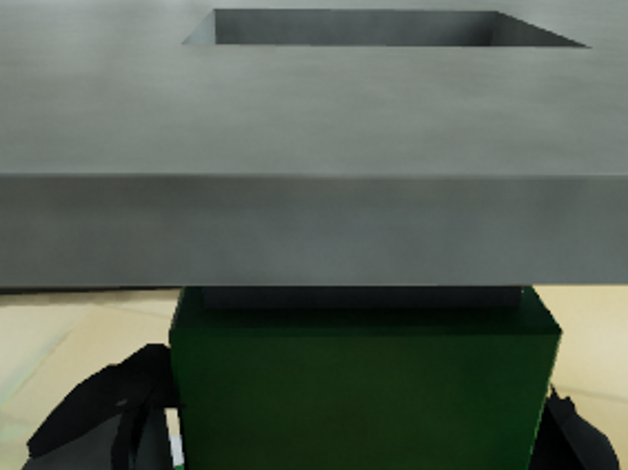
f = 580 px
Tell me how much more distant the spot at column 56, row 382 is than the spot at column 307, row 395. In cm, please. Reply in plain English.

by 23.1 cm

Determine the distance from the spot at column 118, row 444 to the spot at column 7, row 320. In cm, please. Reply in plain English.

About 33.6 cm, straight-line.

Estimate, in the real 3D scene, the distance from the spot at column 307, row 395 to the spot at column 611, row 67. In cm, please. Reply in plain English.

Just about 6.2 cm.

Of the two, the spot at column 611, row 67 and the spot at column 118, row 444, which is closest to the camera? Reply in plain English.

The spot at column 611, row 67.

Which is more close to camera, the spot at column 7, row 320 or the spot at column 518, row 298? Reply in plain English.

The spot at column 518, row 298 is closer to the camera.

Quick one: depth of the spot at column 229, row 52 in cm? Reply in plain English.

It's roughly 6.8 cm from the lens.

